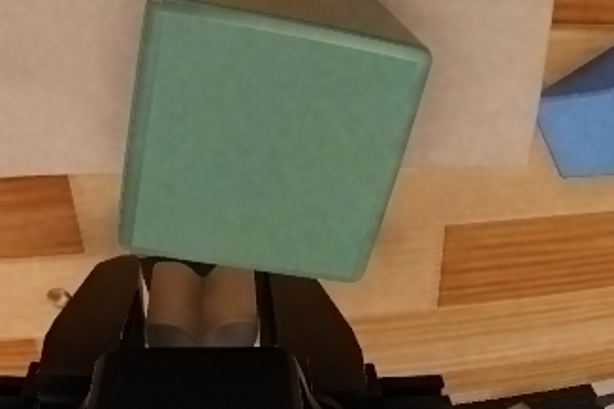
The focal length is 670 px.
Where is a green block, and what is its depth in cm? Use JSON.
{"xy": [296, 189], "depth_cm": 6.9}
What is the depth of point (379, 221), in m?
0.07
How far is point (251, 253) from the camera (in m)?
0.07
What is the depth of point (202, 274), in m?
0.16
